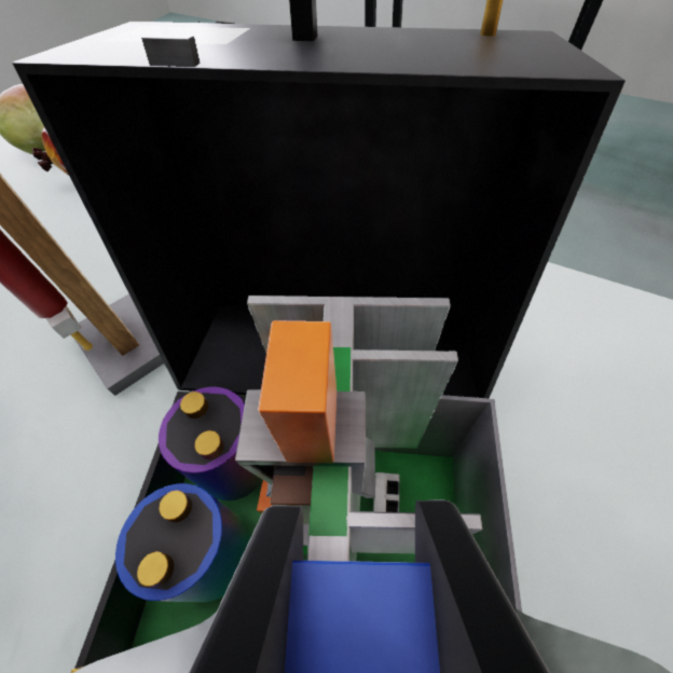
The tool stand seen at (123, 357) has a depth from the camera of 30 cm.
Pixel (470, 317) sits 26 cm from the camera.
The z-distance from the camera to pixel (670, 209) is 145 cm.
